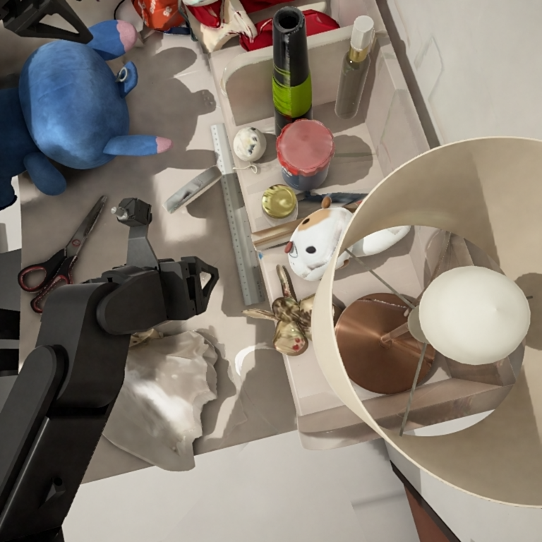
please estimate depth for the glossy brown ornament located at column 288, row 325 I'd estimate 479 mm.
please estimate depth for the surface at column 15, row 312 I'd estimate 976 mm.
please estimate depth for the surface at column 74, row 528 I'd estimate 1270 mm.
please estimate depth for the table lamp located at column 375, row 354 I'd estimate 451 mm.
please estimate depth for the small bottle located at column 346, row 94 I'd estimate 483 mm.
